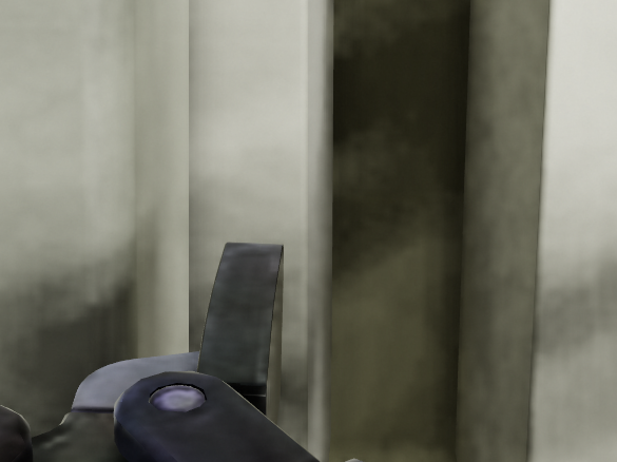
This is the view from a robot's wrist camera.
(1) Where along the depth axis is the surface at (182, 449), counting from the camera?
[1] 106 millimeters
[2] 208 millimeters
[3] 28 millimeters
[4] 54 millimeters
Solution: 1
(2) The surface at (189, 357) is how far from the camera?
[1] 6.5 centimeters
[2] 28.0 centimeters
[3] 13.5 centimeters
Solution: 3
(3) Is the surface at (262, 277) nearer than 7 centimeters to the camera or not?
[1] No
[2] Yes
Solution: 1
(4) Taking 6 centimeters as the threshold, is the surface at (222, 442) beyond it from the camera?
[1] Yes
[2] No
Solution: 1
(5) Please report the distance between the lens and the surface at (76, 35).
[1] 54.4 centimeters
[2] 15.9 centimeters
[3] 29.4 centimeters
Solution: 2
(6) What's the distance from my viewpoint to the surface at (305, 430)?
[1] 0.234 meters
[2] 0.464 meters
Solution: 1
